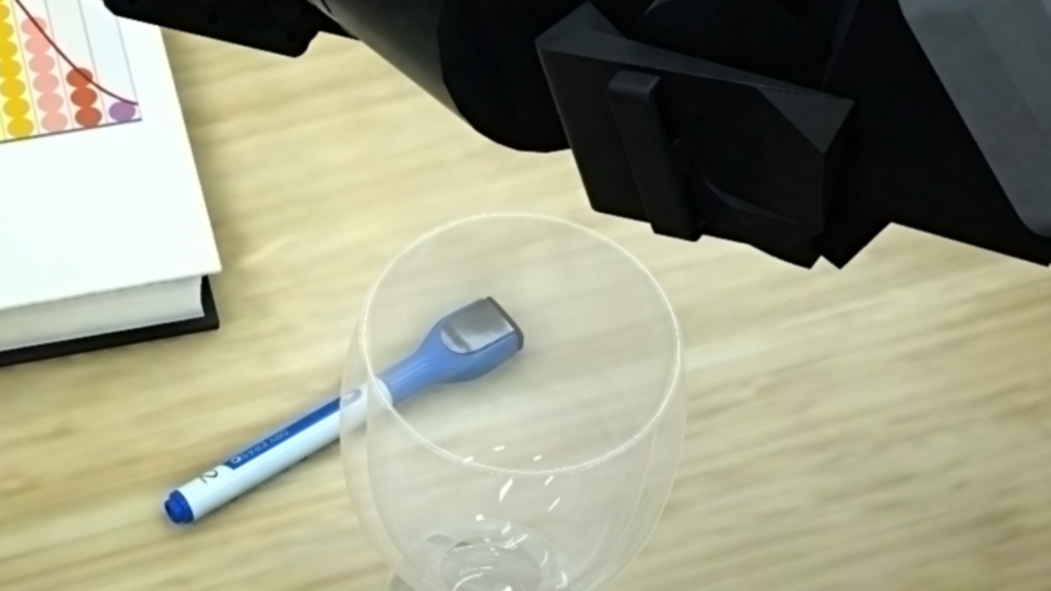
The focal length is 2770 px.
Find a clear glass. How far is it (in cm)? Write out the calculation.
Pixel: (445, 403)
Edges: (341, 401), (686, 401)
Span in pixels = 686 - 341 = 345 px
True span: about 8.4 cm
Depth = focal length * true span / span in pixels = 2770 * 8.4 / 345 = 67.4 cm
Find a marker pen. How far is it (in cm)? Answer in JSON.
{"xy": [276, 452], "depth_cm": 80.0}
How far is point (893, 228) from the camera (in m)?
0.86
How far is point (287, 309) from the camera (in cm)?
84.4
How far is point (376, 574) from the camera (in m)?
0.78
